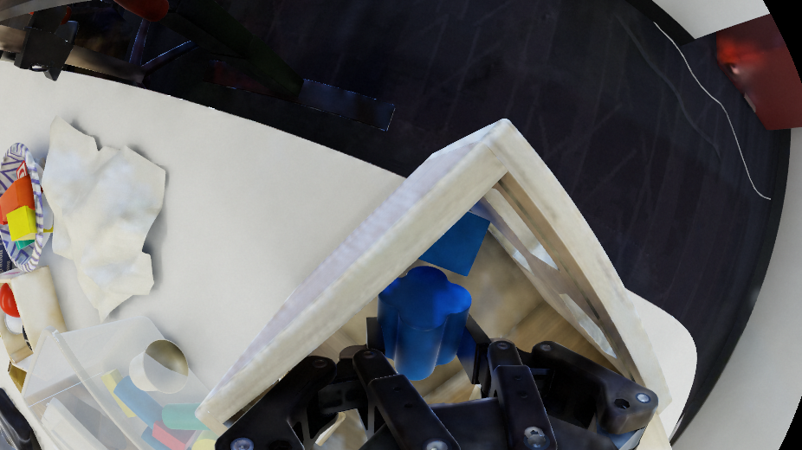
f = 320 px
[request] Gripper needs to go left or right to reach the orange-red block located at (24,193)? Reply in plain English.
[reply] left
[request] lateral offset of the crumpled white sheet located at (108,193) from the end effector's fingertips. Reply in plain English.
[reply] It comes to 23.9 cm left.
[request] Relative to the gripper, how far over to the left or right is the yellow block located at (24,229)? Reply in plain English.
[reply] Best guess: 36.3 cm left.
[request] What is the remaining forward travel for the fingers to reach the crumpled white sheet located at (108,193)? Reply in plain English.
[reply] 6.1 cm along the approach axis.
[request] Estimate how much forward motion is left before the fingertips draw level with the orange-red block located at (24,193). Reply in plain English.
[reply] Roughly 5.2 cm.
